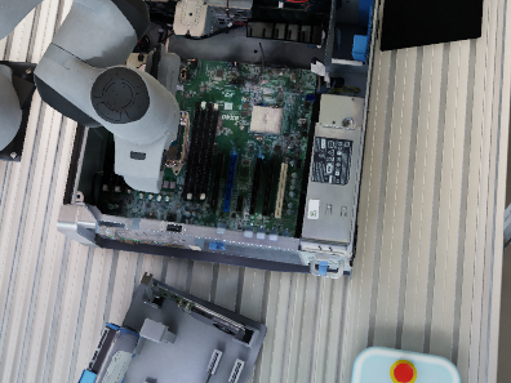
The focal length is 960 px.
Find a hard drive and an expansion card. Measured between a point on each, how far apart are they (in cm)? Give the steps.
Hard drive: pixel (119, 355), depth ≈ 136.5 cm
Expansion card: pixel (205, 319), depth ≈ 139.8 cm
Offset across the image ≈ 13.1 cm
Depth offset = 139.8 − 136.5 = 3.3 cm
Straight-line distance = √(offset across the image² + depth offset²) = √(13.1² + 3.3²) = 13.5 cm
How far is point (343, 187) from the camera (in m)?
1.314
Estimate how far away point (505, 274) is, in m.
2.043
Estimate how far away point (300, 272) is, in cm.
144.2
